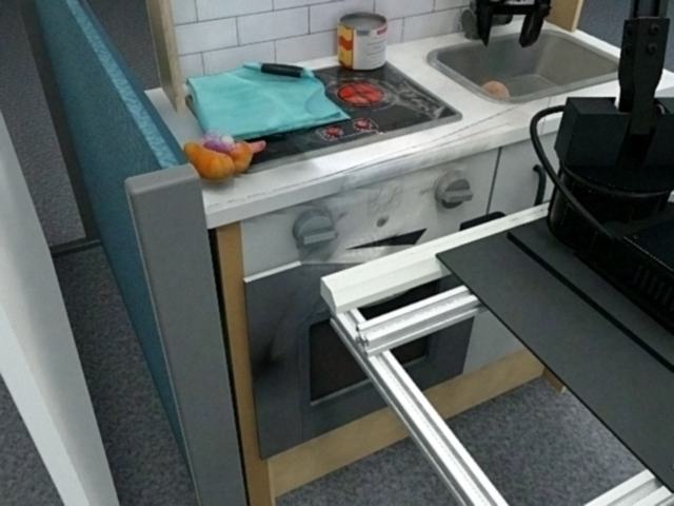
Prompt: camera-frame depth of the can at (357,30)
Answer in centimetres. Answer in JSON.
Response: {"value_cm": 79}

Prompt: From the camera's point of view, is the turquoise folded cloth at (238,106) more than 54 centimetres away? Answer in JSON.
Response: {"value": true}

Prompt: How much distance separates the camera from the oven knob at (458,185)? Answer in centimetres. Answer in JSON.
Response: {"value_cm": 72}

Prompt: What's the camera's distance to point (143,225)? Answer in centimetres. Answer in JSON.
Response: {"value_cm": 39}

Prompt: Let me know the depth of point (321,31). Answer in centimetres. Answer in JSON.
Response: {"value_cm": 85}

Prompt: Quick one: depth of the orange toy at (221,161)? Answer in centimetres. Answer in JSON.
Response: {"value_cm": 59}

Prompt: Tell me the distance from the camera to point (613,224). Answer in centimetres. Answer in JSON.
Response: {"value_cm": 52}

